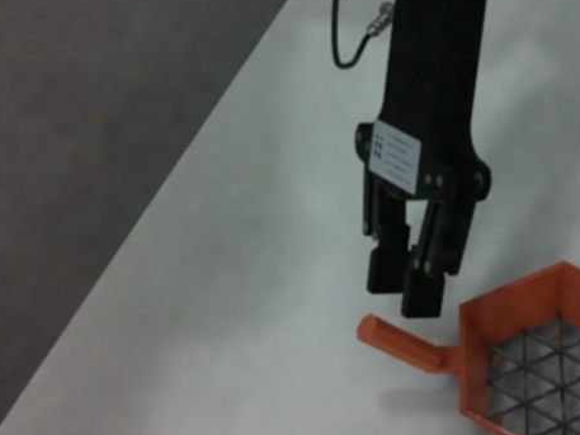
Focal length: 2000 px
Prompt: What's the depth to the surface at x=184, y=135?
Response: 1.961 meters

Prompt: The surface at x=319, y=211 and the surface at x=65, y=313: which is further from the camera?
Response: The surface at x=65, y=313

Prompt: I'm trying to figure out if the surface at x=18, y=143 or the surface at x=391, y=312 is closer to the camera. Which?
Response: The surface at x=391, y=312

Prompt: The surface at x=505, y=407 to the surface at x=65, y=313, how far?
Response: 0.942 meters

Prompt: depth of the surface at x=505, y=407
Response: 0.943 meters

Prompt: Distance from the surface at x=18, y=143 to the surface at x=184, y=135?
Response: 0.162 meters

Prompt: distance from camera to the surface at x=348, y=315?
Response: 0.968 meters

